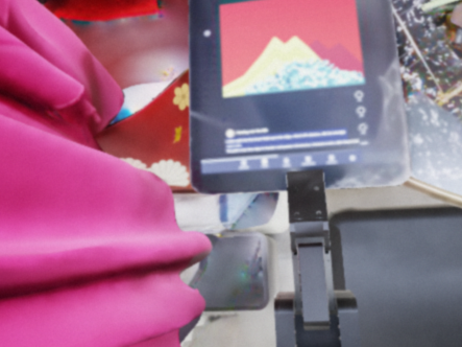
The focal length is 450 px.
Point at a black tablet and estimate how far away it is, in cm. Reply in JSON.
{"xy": [280, 1], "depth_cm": 39.2}
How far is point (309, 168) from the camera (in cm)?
35.4
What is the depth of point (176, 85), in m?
0.51
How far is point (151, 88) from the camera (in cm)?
79.5
